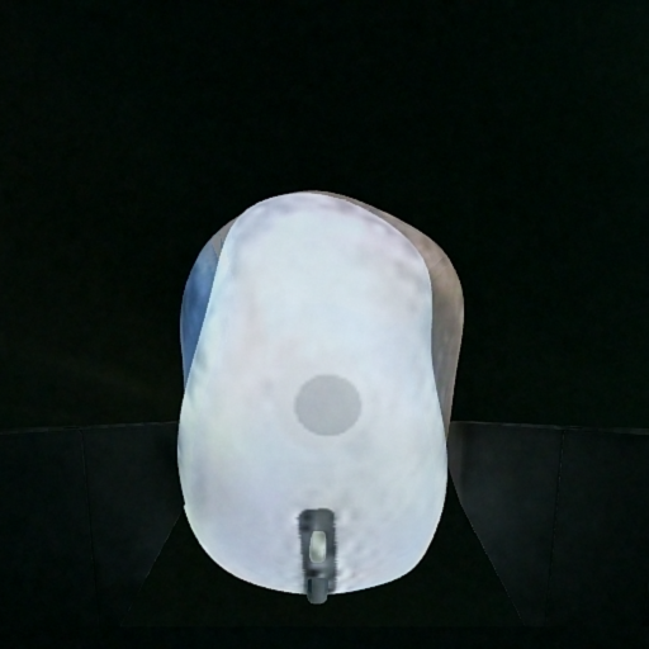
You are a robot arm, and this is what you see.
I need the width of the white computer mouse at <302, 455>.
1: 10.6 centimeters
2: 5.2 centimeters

2

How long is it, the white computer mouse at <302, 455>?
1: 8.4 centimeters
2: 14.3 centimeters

1

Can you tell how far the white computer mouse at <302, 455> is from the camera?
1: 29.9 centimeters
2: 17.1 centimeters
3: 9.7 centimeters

3

